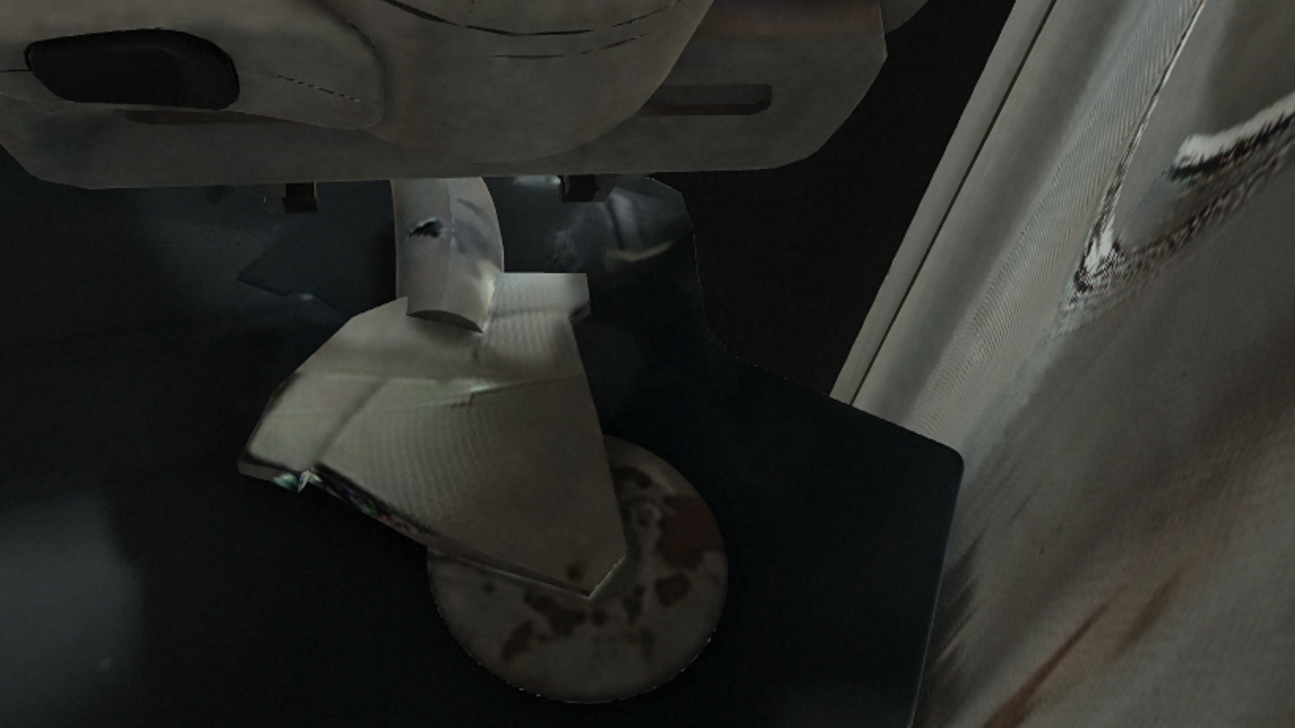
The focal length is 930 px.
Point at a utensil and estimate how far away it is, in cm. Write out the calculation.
Location: (597, 574)
Edge pixels: (352, 318), (721, 614)
Span in the image = √((721 − 352)² + (614 − 318)²) = 473 px
Physical span ≈ 12.7 cm
Distance = focal length × physical span / span in the image = 930 × 12.7 / 473 = 25.0 cm
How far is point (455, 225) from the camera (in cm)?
28.3
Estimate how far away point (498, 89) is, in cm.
14.2
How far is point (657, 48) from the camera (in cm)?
14.9
